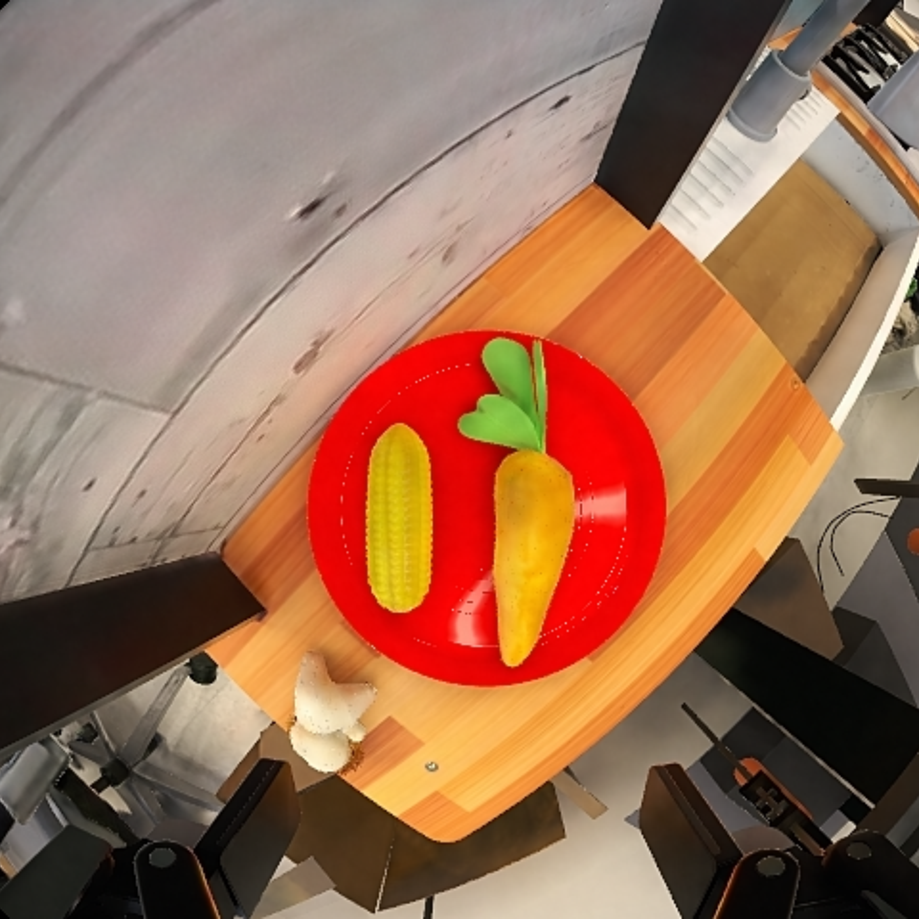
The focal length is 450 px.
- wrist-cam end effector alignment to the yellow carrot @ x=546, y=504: right by 3.3 centimeters; up by 6.5 centimeters
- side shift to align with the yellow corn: left by 3.9 centimeters
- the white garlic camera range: 19.4 centimeters
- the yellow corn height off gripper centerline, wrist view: up by 5.4 centimeters
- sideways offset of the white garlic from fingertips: left by 7.9 centimeters
